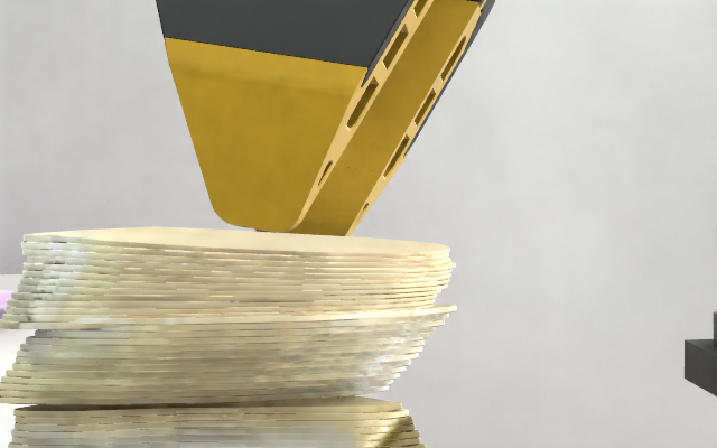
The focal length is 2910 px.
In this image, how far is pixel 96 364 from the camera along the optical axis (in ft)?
1.80

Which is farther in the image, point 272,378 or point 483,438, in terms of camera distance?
point 483,438

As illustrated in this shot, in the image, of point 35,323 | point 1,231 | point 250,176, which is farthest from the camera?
point 1,231

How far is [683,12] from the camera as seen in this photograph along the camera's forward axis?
124.7cm

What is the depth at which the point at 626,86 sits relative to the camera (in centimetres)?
124.6

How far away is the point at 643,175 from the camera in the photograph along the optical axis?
1.25 metres

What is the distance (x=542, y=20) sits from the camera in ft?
4.06

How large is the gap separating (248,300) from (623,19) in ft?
2.37

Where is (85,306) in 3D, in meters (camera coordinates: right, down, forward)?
(-0.051, 0.015, 0.547)

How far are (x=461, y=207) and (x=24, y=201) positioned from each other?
7.29 inches

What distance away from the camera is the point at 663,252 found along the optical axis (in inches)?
49.47

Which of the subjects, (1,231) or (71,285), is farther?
(1,231)

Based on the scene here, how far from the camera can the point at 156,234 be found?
569mm

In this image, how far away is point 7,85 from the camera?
3.942 ft

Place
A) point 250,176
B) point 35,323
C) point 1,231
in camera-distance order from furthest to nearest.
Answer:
point 1,231, point 35,323, point 250,176

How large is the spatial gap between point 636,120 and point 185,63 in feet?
2.49

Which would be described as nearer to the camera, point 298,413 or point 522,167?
point 298,413

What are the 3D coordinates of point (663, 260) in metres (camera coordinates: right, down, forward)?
(0.132, 0.016, 1.257)

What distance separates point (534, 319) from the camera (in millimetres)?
1250

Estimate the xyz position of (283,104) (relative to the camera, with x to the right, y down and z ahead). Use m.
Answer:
(-0.013, -0.021, 0.504)

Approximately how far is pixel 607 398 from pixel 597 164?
10.2 centimetres

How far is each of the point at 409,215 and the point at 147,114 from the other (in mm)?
120

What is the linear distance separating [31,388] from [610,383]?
0.72m
